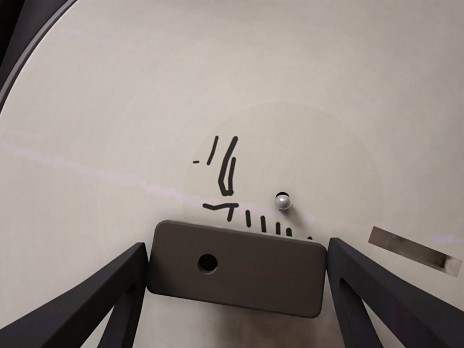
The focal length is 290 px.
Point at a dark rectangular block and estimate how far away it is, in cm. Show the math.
Position in the image: (267, 271)
Endpoints: (150, 253), (324, 281)
Size in the image = sqrt((324 - 150)^2 + (281 - 253)^2) = 176 px
Real size ≈ 6.8 cm
Depth = focal length * real size / size in the image = 290 * 6.8 / 176 = 11.2 cm
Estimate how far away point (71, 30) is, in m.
0.150
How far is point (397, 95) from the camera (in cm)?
14.5
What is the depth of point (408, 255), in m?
0.138
